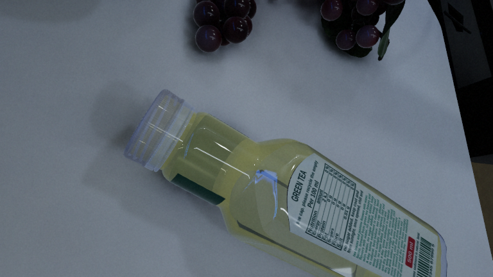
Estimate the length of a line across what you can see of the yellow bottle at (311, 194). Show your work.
Physical size ≈ 6.5 cm
Edges: (274, 256), (332, 160)
Size in pixels = √((332 - 274)² + (256 - 160)²) = 112 px
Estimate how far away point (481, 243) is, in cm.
29.4
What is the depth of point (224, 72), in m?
0.205
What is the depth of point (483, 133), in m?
0.384
